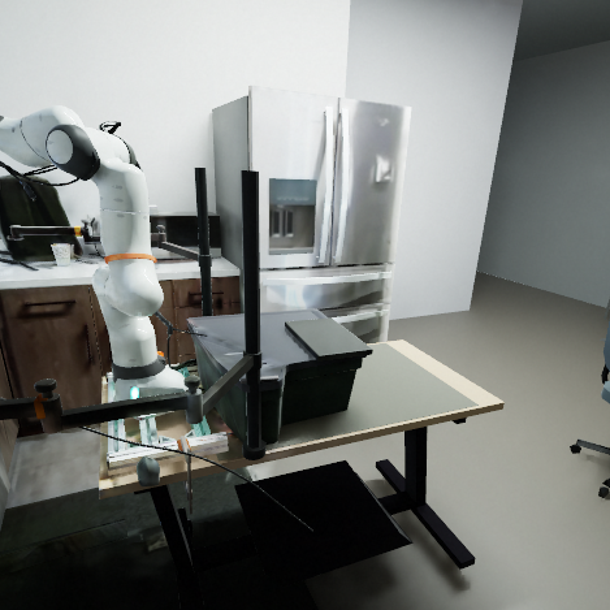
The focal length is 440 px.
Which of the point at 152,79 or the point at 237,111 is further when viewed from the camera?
the point at 152,79

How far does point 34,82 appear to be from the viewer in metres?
2.486

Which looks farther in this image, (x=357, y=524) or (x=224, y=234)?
(x=224, y=234)

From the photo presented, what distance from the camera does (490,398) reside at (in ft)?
4.688

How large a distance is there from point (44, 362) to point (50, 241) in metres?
0.660

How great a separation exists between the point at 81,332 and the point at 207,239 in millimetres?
1242

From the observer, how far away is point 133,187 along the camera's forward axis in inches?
42.25

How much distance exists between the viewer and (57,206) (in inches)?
97.47

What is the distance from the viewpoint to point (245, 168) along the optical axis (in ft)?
7.744

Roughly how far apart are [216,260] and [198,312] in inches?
15.38

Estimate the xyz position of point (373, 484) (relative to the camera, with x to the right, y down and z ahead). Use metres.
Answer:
(0.338, 0.879, 2.069)

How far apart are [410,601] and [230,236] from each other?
211.3cm

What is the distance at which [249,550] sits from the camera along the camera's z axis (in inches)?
59.66

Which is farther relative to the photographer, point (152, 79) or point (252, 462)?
point (152, 79)

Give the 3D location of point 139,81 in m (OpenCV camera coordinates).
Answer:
(-0.932, -1.260, 2.676)

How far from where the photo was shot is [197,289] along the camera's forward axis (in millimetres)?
2506

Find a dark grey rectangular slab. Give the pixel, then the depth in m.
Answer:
(321,342), 1.266 m

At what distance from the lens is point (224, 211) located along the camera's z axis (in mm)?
2830
